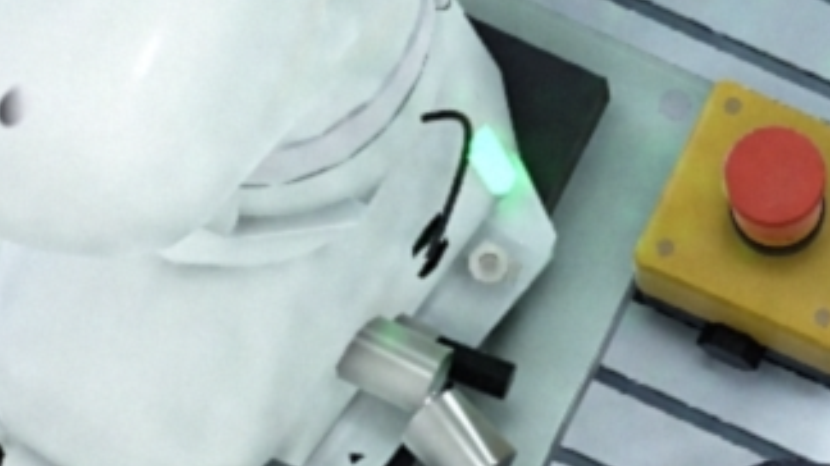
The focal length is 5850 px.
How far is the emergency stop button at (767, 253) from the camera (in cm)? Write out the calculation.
Real size ≈ 8.7 cm
Edges: (718, 360), (829, 123)
Apparent size = √((829 - 718)² + (360 - 123)²) = 262 px
Distance = focal length · real size / apparent size = 5850 · 8.7 / 262 = 194.3 cm
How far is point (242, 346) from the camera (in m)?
1.813
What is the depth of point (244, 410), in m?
1.823
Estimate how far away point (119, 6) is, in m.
1.527
